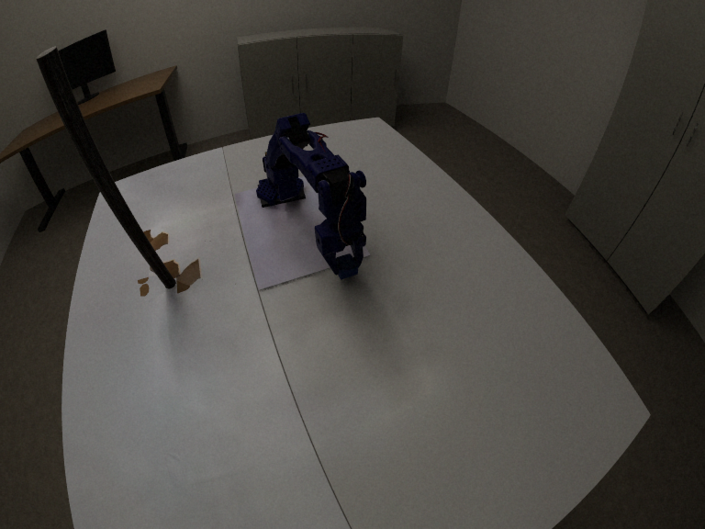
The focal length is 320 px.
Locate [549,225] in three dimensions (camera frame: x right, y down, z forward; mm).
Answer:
(1305, -259, 1829)

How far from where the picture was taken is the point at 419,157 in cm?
83.4

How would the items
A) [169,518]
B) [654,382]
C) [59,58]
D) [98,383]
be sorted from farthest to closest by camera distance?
[654,382], [98,383], [169,518], [59,58]

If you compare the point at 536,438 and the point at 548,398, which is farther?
the point at 548,398

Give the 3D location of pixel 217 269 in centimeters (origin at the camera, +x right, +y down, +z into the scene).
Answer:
(-24.9, 0.9, 55.2)

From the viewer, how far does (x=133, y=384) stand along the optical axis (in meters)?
0.393

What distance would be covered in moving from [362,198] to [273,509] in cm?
42.6

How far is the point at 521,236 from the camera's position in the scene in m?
1.740

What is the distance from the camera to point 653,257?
1229 mm

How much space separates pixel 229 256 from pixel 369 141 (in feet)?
1.777

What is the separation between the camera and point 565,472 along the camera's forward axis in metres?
0.319

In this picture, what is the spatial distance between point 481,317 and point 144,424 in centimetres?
55.8

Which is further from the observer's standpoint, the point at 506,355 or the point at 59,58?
the point at 506,355

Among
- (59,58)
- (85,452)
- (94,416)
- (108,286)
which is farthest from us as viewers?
(108,286)

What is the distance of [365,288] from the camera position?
1.754 feet

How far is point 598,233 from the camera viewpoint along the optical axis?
1596mm

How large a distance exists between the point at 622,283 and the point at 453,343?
187.9cm

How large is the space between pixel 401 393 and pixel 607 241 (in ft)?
6.295

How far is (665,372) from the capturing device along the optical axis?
3.586ft

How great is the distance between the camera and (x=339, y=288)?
53.3cm

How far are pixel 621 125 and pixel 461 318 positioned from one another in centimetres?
174.7

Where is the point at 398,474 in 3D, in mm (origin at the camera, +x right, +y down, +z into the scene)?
(59, 265, 340)
